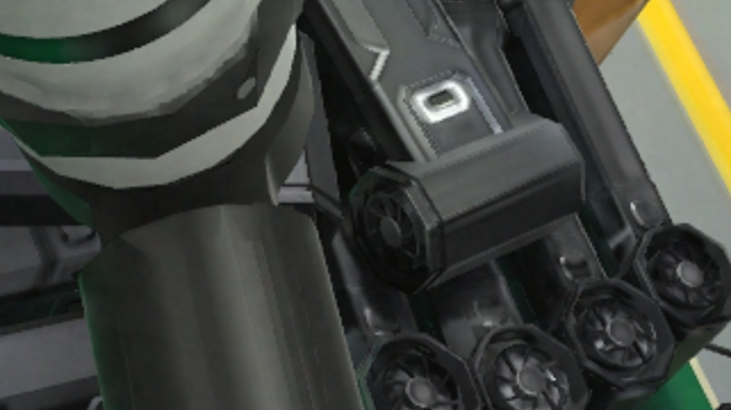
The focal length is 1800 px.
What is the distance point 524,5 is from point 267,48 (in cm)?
37.6

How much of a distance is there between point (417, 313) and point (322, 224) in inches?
2.55

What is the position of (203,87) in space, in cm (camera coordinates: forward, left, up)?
(28.4, 2.5, 1.8)

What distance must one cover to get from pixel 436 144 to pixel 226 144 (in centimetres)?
25.3

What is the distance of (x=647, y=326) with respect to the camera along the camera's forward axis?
22.91 inches

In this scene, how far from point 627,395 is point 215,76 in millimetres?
315

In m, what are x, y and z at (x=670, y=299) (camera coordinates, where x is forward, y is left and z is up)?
(0.594, -0.101, -0.031)

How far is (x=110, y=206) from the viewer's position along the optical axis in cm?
31.7

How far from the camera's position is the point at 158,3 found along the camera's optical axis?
257 mm

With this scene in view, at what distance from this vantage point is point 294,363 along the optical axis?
29.4cm

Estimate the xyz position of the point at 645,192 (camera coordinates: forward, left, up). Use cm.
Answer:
(62.3, -9.7, 0.4)

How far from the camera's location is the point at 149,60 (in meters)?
0.27

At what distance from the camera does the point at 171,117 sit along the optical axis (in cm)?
28.0

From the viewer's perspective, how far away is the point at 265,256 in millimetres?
301

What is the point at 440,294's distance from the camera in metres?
0.57

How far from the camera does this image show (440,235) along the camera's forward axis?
1.768 ft

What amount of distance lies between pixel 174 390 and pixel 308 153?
0.752 ft
